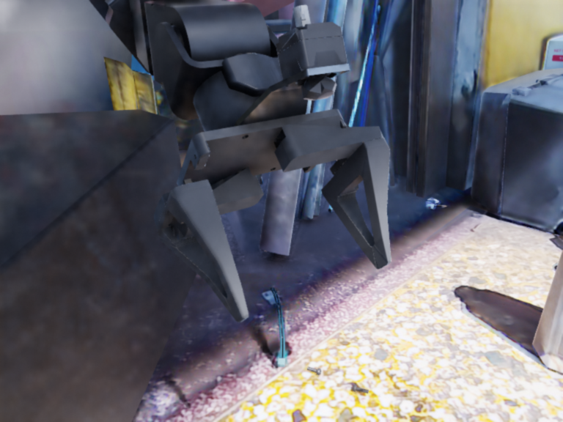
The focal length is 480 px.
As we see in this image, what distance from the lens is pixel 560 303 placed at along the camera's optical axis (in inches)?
18.70

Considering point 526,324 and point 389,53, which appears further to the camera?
point 389,53

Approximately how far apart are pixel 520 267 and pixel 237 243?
434 mm

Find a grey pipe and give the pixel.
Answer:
(282, 231)

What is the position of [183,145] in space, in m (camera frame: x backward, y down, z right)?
(-1.168, -0.160, -0.239)

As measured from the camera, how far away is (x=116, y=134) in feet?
1.657

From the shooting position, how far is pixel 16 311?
0.268 metres

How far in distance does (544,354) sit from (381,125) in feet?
2.105

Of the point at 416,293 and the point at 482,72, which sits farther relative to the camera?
the point at 482,72

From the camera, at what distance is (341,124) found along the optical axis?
1.001ft

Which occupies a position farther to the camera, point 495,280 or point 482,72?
point 482,72

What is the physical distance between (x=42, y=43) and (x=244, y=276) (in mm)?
906

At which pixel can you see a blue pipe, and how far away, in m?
(306, 209), 0.857 m

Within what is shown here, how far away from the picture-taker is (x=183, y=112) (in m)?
0.329

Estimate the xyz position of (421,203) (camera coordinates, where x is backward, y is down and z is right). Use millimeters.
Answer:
(-909, -15, 265)

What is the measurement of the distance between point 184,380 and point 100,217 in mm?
239

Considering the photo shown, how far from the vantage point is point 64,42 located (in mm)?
1204

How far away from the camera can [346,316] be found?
60.7 centimetres

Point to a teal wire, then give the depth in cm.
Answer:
(282, 363), 53.1 cm

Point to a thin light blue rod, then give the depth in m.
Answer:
(356, 102), 0.917 m

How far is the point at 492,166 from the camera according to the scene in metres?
0.819
